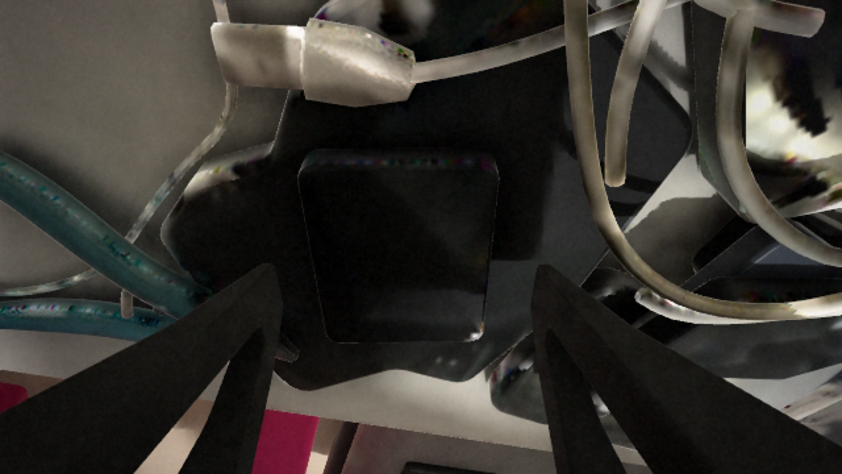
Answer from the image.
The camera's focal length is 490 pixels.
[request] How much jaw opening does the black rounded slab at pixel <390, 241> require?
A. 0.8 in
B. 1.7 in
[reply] B
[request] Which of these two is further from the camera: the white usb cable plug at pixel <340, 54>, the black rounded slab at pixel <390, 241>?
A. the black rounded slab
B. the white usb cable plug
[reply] A
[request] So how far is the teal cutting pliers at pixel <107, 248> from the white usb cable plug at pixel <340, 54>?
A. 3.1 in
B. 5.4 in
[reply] A
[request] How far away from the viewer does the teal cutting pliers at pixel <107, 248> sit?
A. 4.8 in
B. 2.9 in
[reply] A
